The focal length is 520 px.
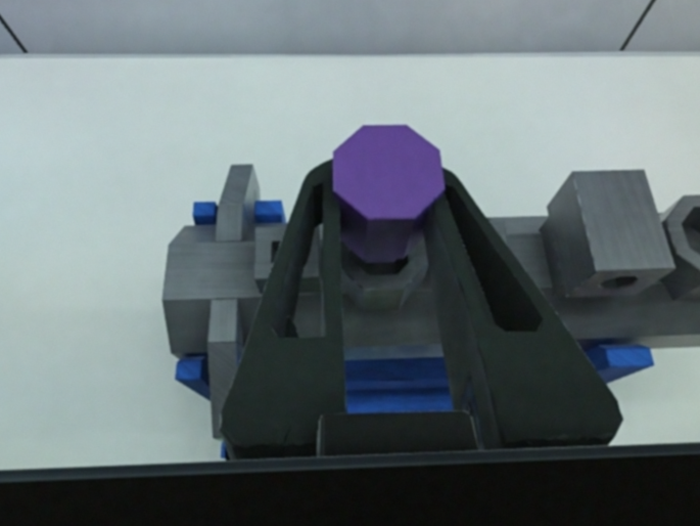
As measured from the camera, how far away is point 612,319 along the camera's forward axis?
15.7cm

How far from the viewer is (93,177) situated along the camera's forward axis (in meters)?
0.305

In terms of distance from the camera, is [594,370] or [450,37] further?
[450,37]

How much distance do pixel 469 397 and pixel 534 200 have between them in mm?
243

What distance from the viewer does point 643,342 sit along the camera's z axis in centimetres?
16.7

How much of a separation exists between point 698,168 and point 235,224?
0.964 ft

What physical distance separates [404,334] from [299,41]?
0.250 m

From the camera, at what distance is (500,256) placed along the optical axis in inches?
3.72

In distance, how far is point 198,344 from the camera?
6.13 inches

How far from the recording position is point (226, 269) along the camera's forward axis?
0.154m

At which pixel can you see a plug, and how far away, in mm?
(378, 161), 108 mm

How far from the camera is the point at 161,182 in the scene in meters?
0.304

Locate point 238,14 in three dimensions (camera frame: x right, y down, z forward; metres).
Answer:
(-0.069, -0.153, 0.318)

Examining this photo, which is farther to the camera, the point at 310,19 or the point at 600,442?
the point at 310,19

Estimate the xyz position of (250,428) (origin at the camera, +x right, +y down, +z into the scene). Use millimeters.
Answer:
(-13, 22, 68)

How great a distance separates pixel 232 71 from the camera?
33.7 centimetres

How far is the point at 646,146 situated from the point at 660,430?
0.169 m

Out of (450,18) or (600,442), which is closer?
(600,442)
